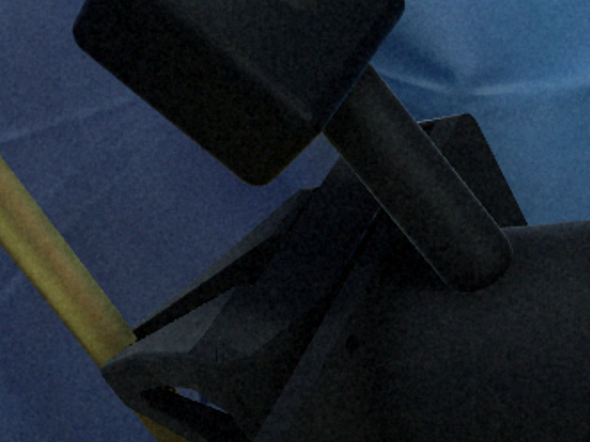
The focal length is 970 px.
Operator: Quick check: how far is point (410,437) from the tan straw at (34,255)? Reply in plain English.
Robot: About 4.4 in, straight-line.
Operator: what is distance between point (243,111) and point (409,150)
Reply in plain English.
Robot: Just about 1.2 in.
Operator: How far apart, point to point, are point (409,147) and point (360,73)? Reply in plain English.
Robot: Estimated: 0.6 in.
